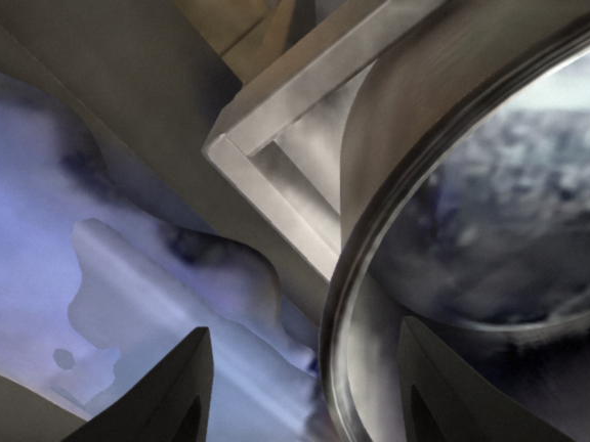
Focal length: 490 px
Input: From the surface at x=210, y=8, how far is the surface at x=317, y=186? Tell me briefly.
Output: Going straight from the surface at x=210, y=8 to the surface at x=317, y=186 covers 75.5cm.
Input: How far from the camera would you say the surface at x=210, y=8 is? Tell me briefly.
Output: The z-distance from the camera to the surface at x=210, y=8 is 86.0cm.
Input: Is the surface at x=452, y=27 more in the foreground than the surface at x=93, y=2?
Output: yes
